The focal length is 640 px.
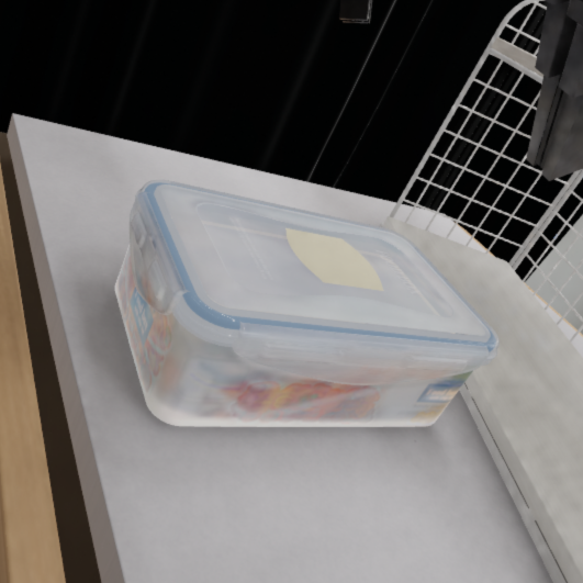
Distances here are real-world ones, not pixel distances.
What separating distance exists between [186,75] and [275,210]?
1.06 metres

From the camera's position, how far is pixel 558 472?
14.60 inches

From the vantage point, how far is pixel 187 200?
0.33 meters

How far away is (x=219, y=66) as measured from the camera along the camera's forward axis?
54.78 inches

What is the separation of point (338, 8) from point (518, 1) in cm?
51.5

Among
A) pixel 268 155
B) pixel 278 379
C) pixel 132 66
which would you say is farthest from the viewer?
pixel 268 155

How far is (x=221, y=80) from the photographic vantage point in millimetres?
1418

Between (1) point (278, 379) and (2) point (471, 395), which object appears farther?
(2) point (471, 395)

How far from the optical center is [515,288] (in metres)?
0.60

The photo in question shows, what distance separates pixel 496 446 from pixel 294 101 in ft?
4.22

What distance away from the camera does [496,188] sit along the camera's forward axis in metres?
1.81

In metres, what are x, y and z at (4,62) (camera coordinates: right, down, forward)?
(-0.546, -0.437, 1.187)

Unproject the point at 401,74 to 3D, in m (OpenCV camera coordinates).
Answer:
(0.301, -0.595, 1.711)

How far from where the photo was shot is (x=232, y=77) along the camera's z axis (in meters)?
1.42

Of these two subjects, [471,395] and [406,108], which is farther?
[406,108]

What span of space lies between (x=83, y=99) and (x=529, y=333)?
3.525 feet

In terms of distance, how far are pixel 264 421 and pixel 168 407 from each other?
51 mm

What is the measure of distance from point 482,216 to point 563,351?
137.7 cm

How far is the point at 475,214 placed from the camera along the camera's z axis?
1827mm

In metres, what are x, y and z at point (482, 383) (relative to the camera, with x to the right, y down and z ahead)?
(0.125, 0.060, 0.420)

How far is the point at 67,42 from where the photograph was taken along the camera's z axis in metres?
1.18

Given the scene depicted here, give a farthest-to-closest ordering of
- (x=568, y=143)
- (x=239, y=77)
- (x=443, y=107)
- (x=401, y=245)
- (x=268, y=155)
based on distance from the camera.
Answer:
(x=443, y=107) > (x=268, y=155) > (x=239, y=77) > (x=401, y=245) > (x=568, y=143)

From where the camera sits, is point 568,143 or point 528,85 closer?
point 568,143
